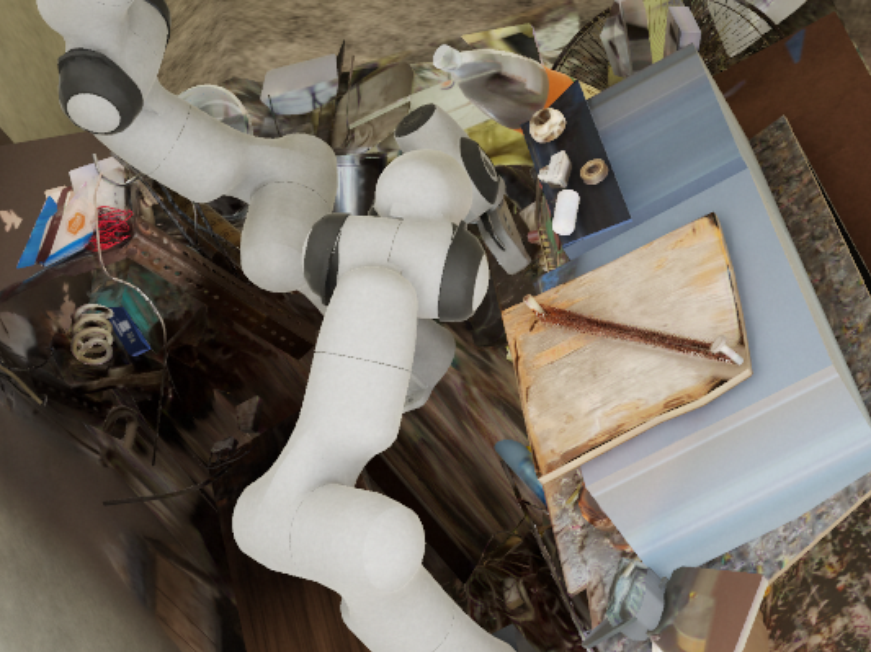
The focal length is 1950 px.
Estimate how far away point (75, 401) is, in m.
3.031
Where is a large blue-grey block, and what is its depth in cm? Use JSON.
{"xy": [750, 430], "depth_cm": 218.8}
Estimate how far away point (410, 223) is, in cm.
227.4
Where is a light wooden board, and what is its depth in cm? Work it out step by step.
Pixel: (608, 347)
Opposite edges: (519, 396), (740, 298)
Span in the image = √((740 − 519)² + (396 − 298)²) = 242 px
Physical span ≈ 29.0 cm
Depth = focal length × physical span ÷ span in the image = 1950 × 29.0 ÷ 242 = 233.7 cm
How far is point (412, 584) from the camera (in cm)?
219.1
